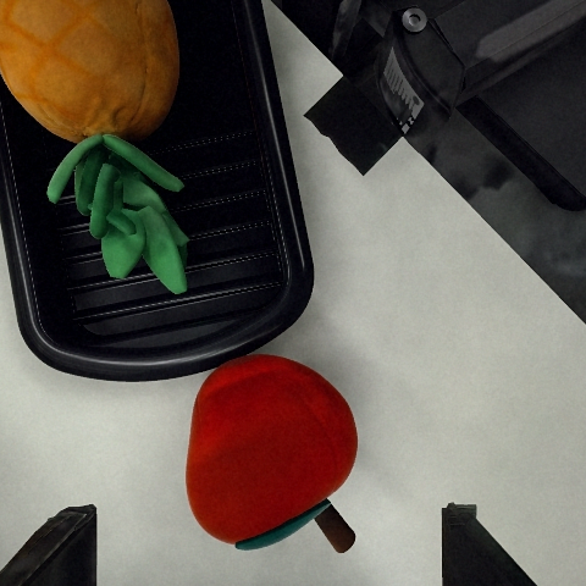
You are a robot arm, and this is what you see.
The off-center distance of the orange toy at pixel 130,56 from the gripper centerline is 6.1 cm left.
Before approaching the red toy fruit at pixel 263,425, the arm must first move 0.4 cm left and 1.3 cm up.
The side of the gripper that the surface at 226,220 is on is the left.
Along where the gripper points, the separation between its tips and the red toy fruit at pixel 263,425 is 4.2 cm.
